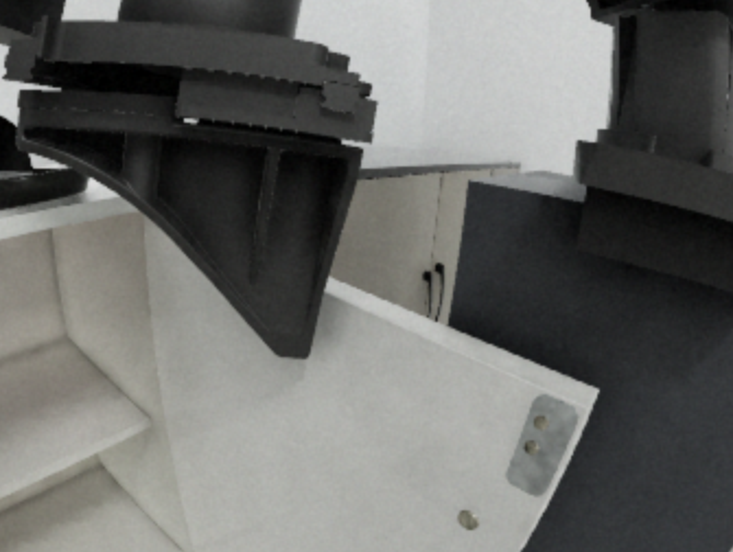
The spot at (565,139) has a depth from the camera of 1.046 meters.
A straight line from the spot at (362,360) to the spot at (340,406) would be 0.026 meters long.
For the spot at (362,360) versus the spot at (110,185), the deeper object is the spot at (362,360).
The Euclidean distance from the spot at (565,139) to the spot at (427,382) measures 1.122 meters.
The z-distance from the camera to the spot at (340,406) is 0.164 meters.
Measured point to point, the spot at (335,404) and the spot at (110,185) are 0.114 meters apart.
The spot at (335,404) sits 0.166 meters from the camera.
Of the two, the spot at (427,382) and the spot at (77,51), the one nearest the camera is the spot at (77,51).
